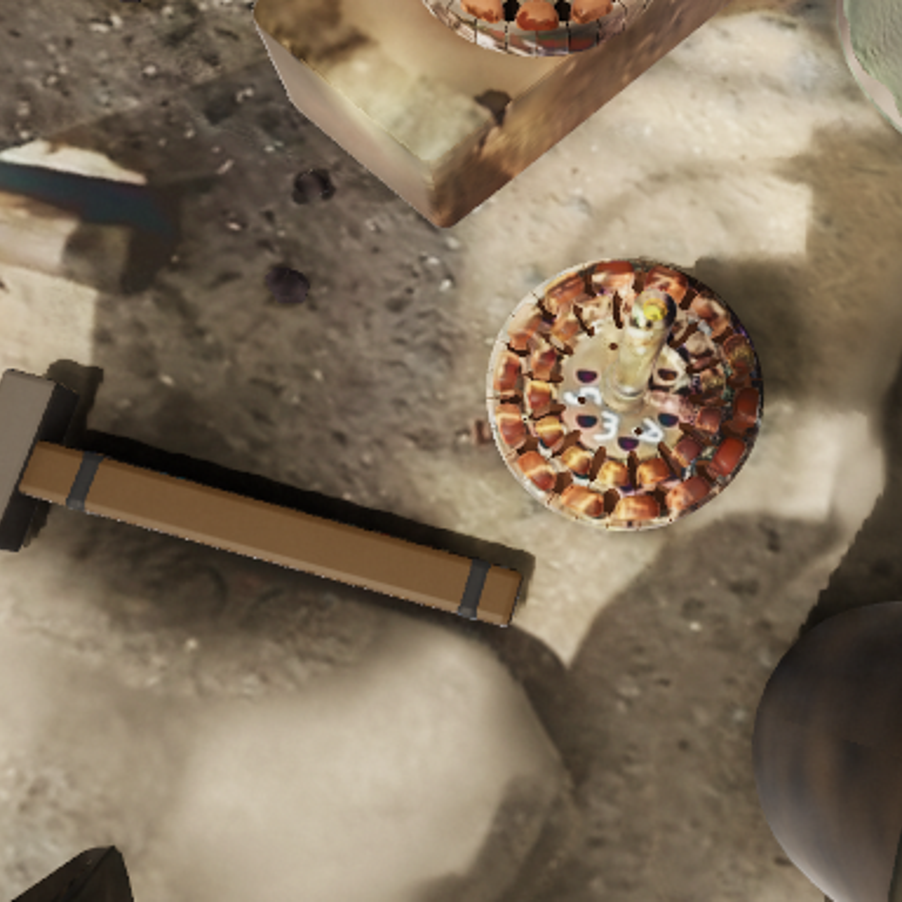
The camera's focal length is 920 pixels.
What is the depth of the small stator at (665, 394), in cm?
43.7
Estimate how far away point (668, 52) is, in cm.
48.9
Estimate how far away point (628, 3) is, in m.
0.398
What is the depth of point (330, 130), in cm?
45.9
